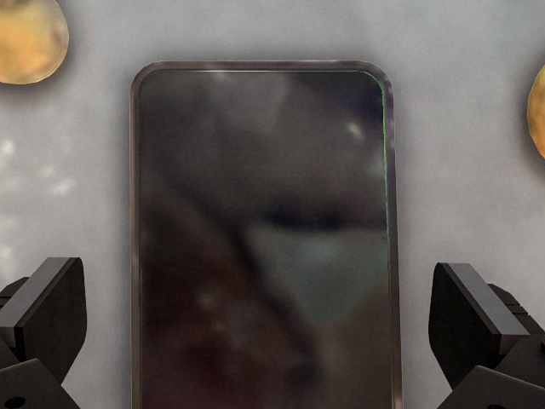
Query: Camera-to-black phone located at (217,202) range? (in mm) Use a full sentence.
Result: From where the picture was taken, the black phone located at (217,202) is about 172 millimeters away.
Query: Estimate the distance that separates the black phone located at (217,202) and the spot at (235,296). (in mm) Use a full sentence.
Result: Going straight from the black phone located at (217,202) to the spot at (235,296) covers 26 millimeters.
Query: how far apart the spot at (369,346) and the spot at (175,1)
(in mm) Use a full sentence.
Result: The 3D distance between the spot at (369,346) and the spot at (175,1) comes to 114 millimeters.
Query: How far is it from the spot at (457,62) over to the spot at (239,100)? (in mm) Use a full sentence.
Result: The segment joining the spot at (457,62) and the spot at (239,100) has a length of 66 millimeters.
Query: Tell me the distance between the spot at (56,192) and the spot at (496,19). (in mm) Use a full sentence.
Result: The segment joining the spot at (56,192) and the spot at (496,19) has a length of 139 millimeters.
